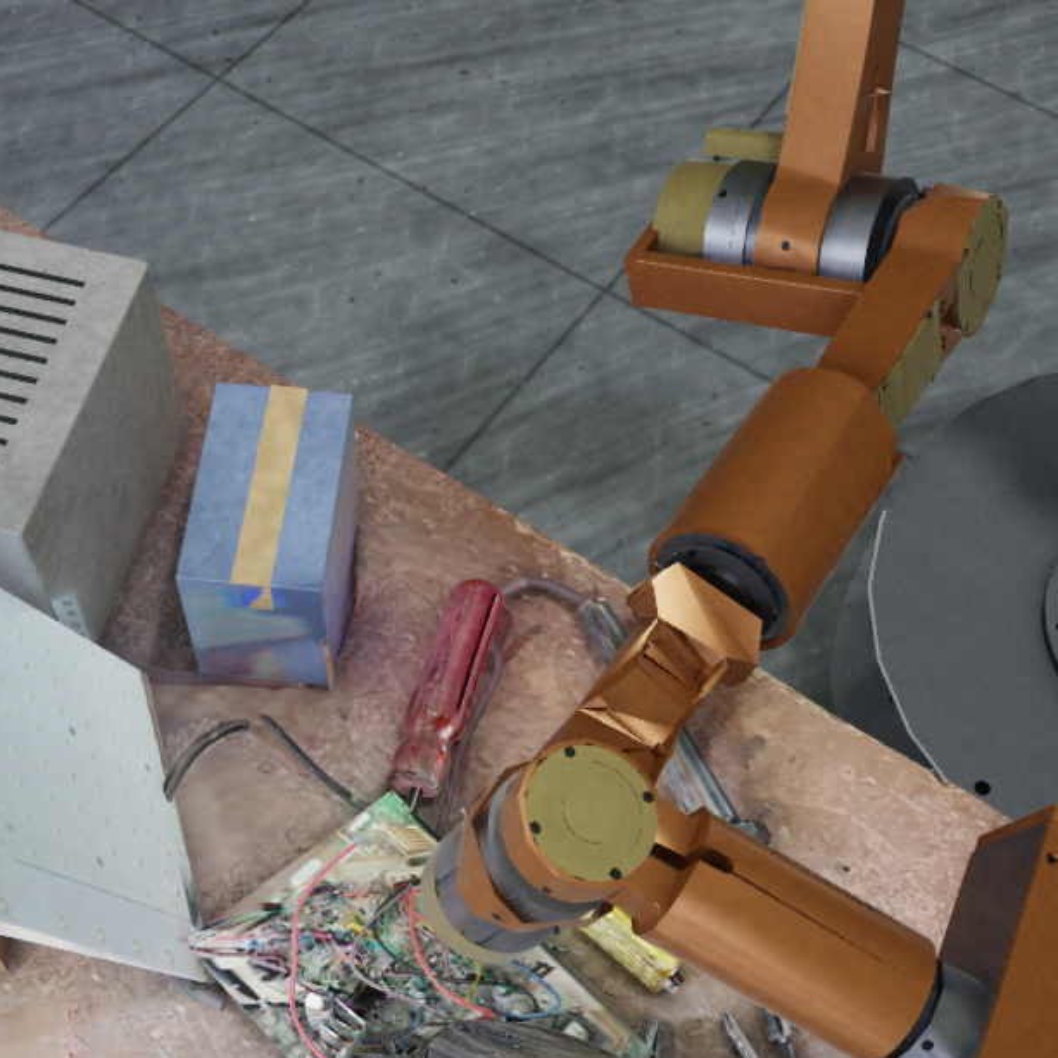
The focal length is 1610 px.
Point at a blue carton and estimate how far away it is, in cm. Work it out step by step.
Location: (283, 454)
Opposite edges: (248, 678), (288, 386)
Size in the image = √((288 - 248)² + (678 - 386)²) = 295 px
Actual size ≈ 13.4 cm
Distance = focal length · actual size / size in the image = 1610 · 13.4 / 295 = 73.1 cm
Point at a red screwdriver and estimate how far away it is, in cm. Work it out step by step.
Location: (453, 696)
Opposite edges: (406, 795), (488, 581)
Size in the image = √((488 - 406)² + (795 - 581)²) = 229 px
Actual size ≈ 10.9 cm
Distance = focal length · actual size / size in the image = 1610 · 10.9 / 229 = 76.6 cm
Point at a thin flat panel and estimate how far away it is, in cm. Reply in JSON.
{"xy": [40, 741], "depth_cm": 63.8}
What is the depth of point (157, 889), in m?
0.669
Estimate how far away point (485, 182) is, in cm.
200.3
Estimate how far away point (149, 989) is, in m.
0.677
